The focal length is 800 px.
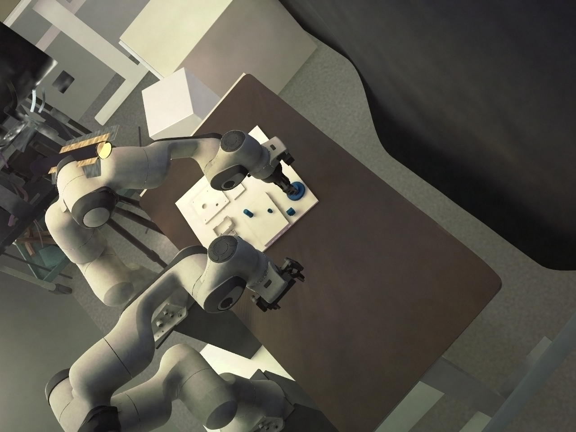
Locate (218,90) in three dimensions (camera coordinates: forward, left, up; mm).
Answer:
(3457, 299, 543)

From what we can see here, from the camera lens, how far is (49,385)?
177.5cm

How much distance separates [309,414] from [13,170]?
6.025ft

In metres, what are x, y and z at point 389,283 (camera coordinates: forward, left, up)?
(2.223, -0.284, -0.187)

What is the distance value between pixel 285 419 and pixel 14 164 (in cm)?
187.2

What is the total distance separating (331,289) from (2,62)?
1663 millimetres

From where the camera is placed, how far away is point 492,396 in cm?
260.9

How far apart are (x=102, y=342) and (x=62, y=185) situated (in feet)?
1.61

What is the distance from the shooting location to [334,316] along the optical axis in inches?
89.29

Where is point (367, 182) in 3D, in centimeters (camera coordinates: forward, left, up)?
(236.8, -23.7, 10.1)

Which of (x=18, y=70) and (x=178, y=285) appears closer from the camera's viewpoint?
(x=178, y=285)

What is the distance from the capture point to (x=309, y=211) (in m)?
2.43

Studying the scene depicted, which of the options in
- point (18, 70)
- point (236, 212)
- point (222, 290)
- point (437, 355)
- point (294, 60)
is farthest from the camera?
point (294, 60)

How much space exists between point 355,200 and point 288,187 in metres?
0.21

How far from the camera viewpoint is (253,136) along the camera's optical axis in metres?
2.63

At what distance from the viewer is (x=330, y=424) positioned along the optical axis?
2472mm

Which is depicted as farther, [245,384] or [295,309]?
[295,309]

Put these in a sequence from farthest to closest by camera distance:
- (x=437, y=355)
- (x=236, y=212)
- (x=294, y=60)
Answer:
(x=294, y=60)
(x=236, y=212)
(x=437, y=355)

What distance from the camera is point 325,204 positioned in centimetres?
241.1

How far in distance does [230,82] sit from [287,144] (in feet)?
3.32

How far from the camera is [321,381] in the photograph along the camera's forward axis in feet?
7.28

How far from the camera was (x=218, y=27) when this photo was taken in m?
3.26

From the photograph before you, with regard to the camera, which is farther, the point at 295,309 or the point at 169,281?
the point at 295,309
